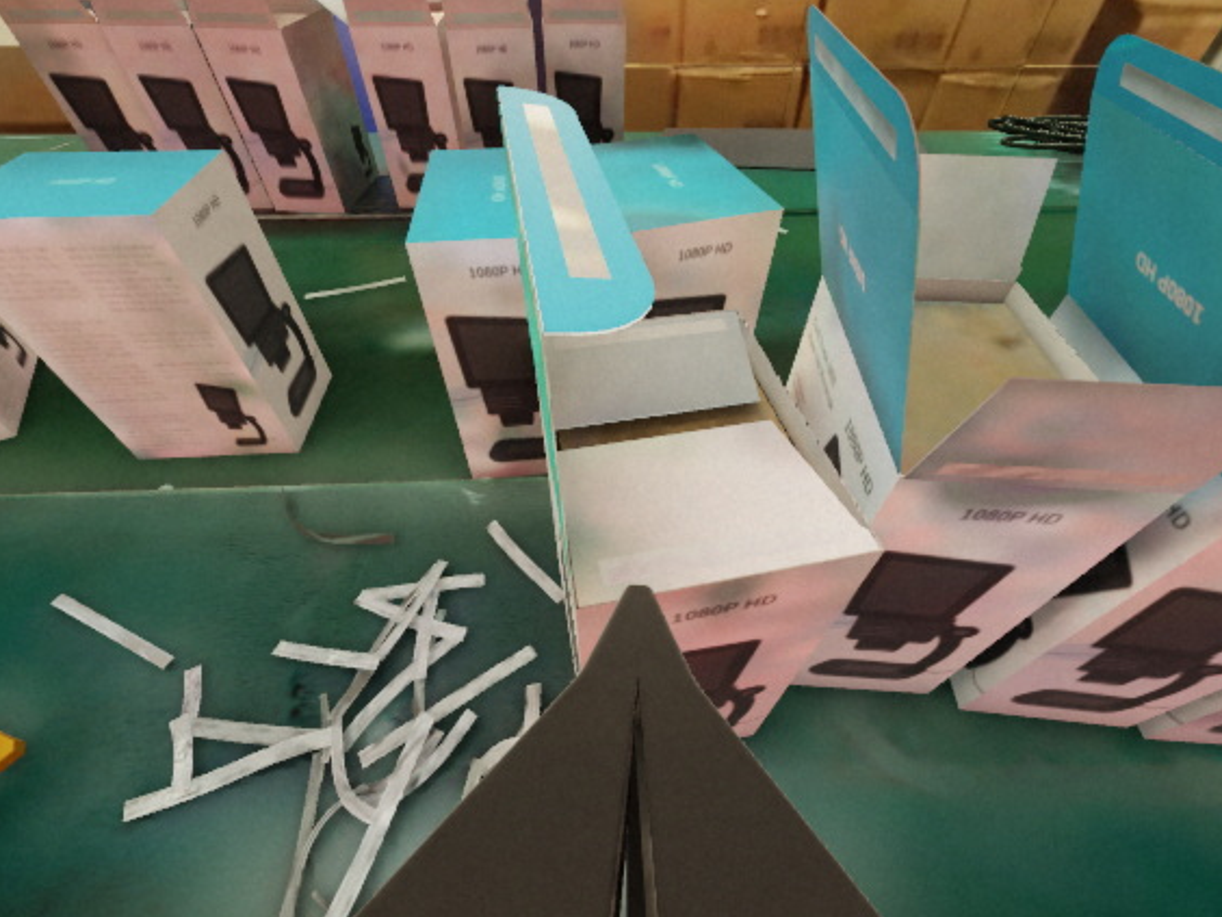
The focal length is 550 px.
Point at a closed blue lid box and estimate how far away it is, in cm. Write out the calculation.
Location: (131, 304)
Edges: (60, 377), (245, 197)
Size in the image = √((245 - 60)² + (377 - 197)²) = 258 px
True size ≈ 20.3 cm
Depth = focal length × true size / size in the image = 550 × 20.3 / 258 = 43.3 cm
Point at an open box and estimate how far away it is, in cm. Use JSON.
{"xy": [694, 456], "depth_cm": 21.8}
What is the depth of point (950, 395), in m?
0.257
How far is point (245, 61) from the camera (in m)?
0.695
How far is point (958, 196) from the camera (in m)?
0.278
